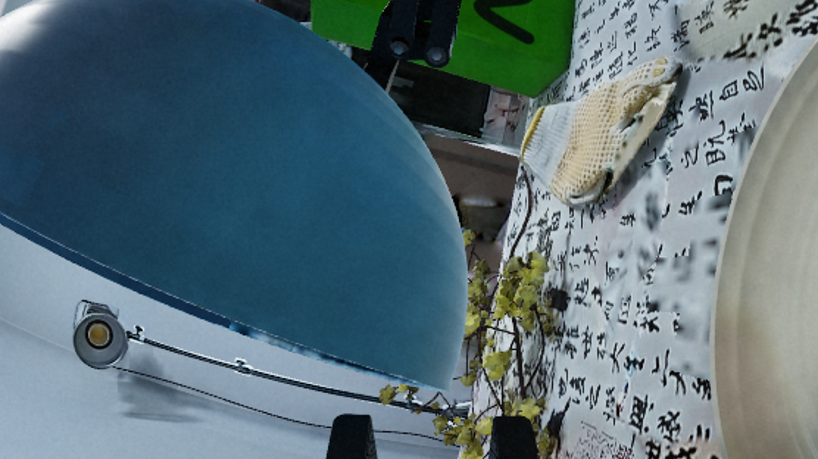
the white yellow work glove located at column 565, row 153 z-depth: 404 mm
lateral gap from the fingertips to the white yellow work glove: right by 108 mm
the yellow flower branches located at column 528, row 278 lateral offset from jaws: right by 67 mm
end effector approach distance the yellow flower branches: 230 mm
